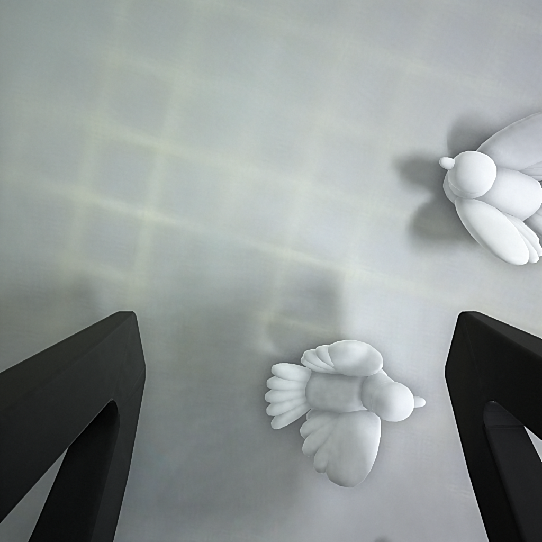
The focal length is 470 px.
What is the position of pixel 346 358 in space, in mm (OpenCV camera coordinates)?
(15, 17, 92)

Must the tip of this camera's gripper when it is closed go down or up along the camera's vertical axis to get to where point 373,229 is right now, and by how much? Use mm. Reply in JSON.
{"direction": "up", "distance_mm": 22}

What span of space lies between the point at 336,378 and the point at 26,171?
0.084 meters

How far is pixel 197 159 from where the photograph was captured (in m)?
0.106

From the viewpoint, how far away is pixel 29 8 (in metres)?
0.101

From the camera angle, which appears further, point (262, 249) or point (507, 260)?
point (262, 249)

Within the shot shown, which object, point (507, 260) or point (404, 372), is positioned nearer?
point (507, 260)

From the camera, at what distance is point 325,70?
0.104 m

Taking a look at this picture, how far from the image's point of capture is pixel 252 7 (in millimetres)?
102

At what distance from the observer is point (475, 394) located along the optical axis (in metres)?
0.071

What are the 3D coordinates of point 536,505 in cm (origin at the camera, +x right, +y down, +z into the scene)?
(3.5, 3.1, 6.2)

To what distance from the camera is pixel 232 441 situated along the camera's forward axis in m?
0.115

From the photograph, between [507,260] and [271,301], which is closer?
[507,260]

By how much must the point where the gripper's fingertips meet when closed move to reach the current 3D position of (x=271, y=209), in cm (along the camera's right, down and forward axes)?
(-0.4, -2.7, 2.8)

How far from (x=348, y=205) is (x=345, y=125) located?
0.018m

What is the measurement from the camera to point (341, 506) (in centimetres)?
11.7

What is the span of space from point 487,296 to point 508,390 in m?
0.055

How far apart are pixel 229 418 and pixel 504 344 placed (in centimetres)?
7.1

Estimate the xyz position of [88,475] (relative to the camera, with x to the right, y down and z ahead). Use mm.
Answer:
(-25, 28, 64)

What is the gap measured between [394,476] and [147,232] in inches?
3.35

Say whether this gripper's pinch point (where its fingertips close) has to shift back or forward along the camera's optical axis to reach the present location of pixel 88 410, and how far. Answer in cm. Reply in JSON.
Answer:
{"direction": "back", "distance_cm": 2.3}

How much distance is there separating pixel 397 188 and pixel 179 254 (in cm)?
5.3

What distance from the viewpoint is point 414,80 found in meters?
0.104

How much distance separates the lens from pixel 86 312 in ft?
0.359

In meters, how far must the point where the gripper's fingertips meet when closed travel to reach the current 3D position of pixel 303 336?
0.032
